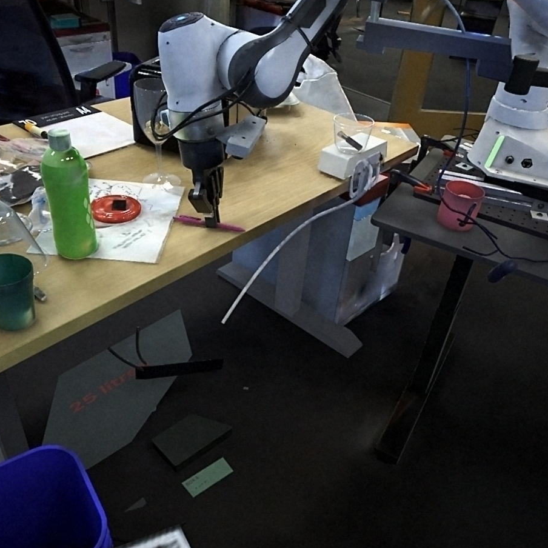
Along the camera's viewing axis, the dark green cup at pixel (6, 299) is 0.7 metres out.
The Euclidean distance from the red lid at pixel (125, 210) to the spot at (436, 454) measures 1.1 metres.
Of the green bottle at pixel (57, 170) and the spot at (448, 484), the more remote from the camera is the spot at (448, 484).
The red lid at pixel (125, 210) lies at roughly 1.0 metres from the camera.
